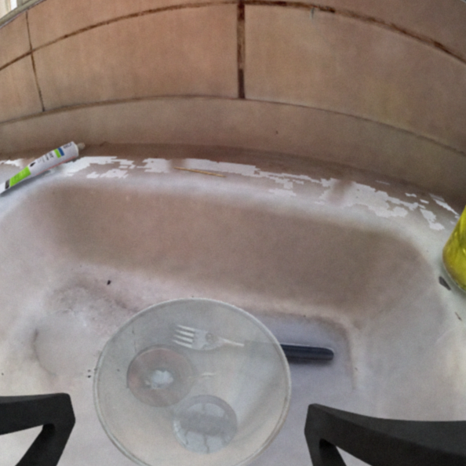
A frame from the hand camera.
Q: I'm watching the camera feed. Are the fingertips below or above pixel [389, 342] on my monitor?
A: below
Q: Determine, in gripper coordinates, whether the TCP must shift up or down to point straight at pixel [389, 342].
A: down
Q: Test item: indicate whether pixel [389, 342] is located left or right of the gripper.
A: right
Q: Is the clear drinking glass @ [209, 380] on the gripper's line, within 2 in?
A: yes
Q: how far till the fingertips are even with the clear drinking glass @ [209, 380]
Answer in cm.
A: 8.0 cm
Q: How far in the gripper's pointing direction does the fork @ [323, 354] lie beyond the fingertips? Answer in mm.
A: 130 mm
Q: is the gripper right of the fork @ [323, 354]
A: no
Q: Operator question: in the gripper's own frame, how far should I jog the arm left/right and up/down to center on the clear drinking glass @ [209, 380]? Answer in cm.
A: right 0.7 cm, down 2.4 cm
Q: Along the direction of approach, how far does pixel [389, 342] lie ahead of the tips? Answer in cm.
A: 11.2 cm
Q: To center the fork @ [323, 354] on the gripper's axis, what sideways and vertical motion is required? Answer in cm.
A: right 11.0 cm, down 3.2 cm
